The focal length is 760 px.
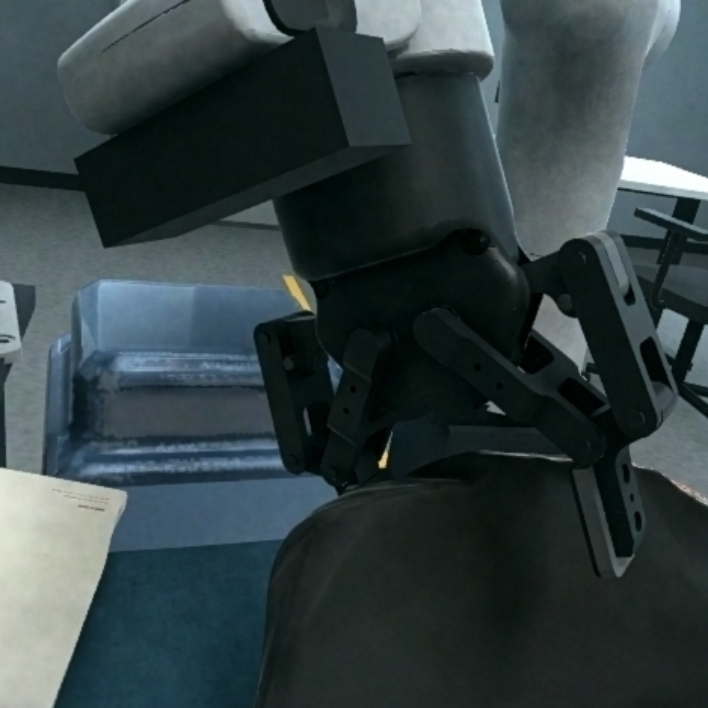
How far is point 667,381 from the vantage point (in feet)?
0.715

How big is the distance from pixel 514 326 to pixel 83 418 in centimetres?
46.7

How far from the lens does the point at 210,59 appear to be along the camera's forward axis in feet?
0.569

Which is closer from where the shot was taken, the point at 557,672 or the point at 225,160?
the point at 225,160

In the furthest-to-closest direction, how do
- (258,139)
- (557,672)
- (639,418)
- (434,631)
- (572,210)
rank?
(572,210) > (557,672) > (434,631) > (639,418) > (258,139)

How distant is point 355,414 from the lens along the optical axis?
26.2 centimetres

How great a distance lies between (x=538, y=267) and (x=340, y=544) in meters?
0.113

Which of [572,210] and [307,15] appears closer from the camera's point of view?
[307,15]

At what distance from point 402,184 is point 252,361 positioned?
442mm

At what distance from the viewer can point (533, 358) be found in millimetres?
248

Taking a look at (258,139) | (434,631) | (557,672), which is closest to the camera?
(258,139)

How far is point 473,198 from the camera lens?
8.69 inches

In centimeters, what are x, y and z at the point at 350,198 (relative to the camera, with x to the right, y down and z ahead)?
(-0.1, -4.4, 21.7)

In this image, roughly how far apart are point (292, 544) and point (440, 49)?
0.167 metres

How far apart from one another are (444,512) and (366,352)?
0.209 ft

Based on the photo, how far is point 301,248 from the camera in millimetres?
234

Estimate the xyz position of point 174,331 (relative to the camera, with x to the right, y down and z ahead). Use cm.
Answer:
(-15.0, -1.9, 66.4)

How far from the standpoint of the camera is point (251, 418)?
2.119 feet

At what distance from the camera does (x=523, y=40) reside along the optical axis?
20.36 inches

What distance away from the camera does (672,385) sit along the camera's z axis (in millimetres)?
219

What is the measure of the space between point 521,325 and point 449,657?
0.130 metres

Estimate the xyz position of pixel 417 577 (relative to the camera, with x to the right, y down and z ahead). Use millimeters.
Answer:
(23, 79, 267)

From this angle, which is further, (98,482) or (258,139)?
(98,482)
